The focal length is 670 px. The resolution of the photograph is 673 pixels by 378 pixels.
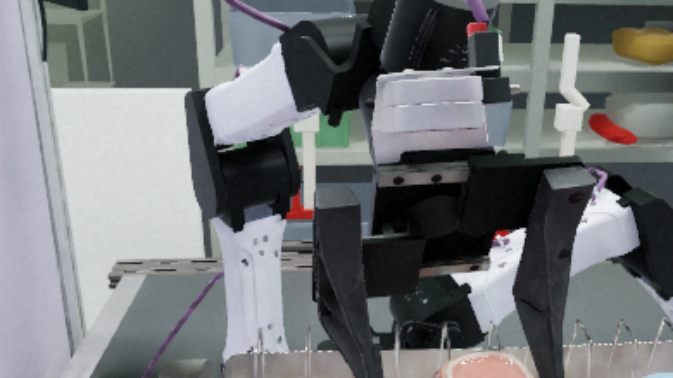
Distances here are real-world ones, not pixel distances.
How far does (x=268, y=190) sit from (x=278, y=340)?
17.9cm

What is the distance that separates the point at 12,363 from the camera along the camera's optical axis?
0.92 m

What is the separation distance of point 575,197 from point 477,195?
5.0 cm

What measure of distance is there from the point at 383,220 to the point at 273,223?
0.33 meters

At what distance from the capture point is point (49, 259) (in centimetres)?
101.4

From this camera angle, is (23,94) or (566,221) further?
(23,94)

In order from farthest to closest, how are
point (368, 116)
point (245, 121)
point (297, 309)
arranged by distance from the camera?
point (297, 309) → point (245, 121) → point (368, 116)

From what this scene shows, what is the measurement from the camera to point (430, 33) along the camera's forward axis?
0.35 meters

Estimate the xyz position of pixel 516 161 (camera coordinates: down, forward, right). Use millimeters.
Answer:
(-14, 336, 92)

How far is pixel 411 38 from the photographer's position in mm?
369

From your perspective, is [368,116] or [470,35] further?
[368,116]

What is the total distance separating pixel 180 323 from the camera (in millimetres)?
843

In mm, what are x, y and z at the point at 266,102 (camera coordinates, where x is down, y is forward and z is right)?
(-70, 551, -56)

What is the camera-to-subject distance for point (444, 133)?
0.33 metres

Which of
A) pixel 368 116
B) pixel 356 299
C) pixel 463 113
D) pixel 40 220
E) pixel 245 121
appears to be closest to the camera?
pixel 463 113

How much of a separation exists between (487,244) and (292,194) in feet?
1.09

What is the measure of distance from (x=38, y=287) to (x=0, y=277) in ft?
0.36

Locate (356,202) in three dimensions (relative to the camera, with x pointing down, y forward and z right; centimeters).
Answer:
(0.6, 31.9, 1.0)

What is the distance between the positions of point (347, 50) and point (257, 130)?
0.574ft

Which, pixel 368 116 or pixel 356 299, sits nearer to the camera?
pixel 356 299

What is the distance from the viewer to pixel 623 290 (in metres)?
1.20

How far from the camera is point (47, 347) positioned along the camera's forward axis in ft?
3.34

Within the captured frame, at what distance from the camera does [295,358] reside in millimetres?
448
